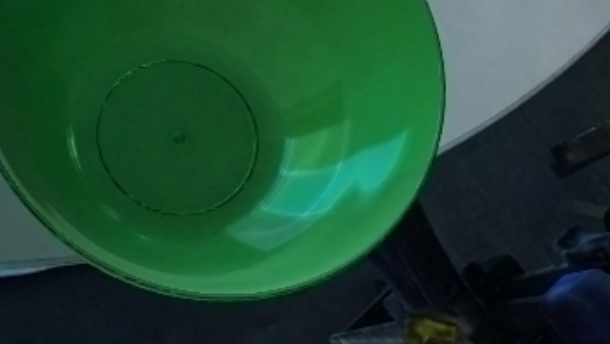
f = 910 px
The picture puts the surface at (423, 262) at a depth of 46 centimetres.
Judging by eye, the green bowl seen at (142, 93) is 37 centimetres from the camera.
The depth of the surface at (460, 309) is 45 centimetres.
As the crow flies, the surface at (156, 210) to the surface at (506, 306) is 17 centimetres.
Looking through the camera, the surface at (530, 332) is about 42 centimetres away.
